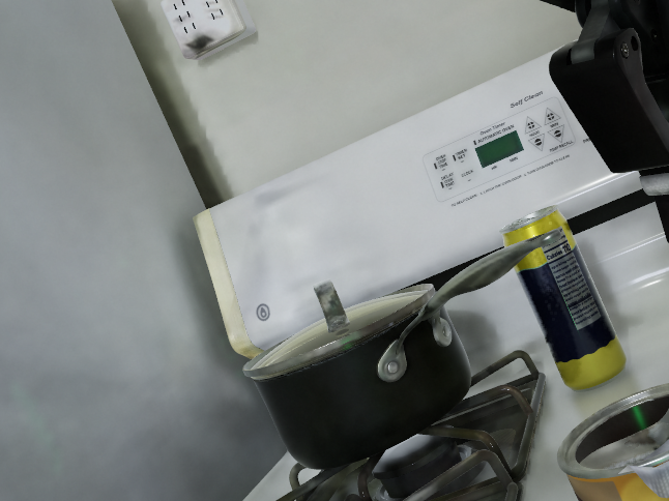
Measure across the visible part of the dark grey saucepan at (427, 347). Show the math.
Real size ≈ 8.0 cm
Edge pixels: (410, 315), (457, 404)
Size in the image = sqrt((457 - 410)^2 + (404 - 315)^2) = 101 px
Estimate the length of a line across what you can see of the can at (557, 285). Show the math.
Real size ≈ 15.1 cm
Edge pixels: (527, 215), (602, 386)
Size in the image = sqrt((602 - 527)^2 + (386 - 215)^2) = 187 px
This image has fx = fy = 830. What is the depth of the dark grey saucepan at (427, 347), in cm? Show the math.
Depth = focal length * real size / size in the image = 830 * 8.0 / 101 = 65.7 cm
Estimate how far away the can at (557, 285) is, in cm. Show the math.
Depth = focal length * real size / size in the image = 830 * 15.1 / 187 = 67.0 cm
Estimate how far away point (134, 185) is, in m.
0.861
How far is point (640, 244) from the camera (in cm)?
80.6
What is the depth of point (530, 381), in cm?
76.4
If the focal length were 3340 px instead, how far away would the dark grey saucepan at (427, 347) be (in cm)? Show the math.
Depth = focal length * real size / size in the image = 3340 * 8.0 / 101 = 264.6 cm
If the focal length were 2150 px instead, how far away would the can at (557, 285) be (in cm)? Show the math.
Depth = focal length * real size / size in the image = 2150 * 15.1 / 187 = 173.6 cm
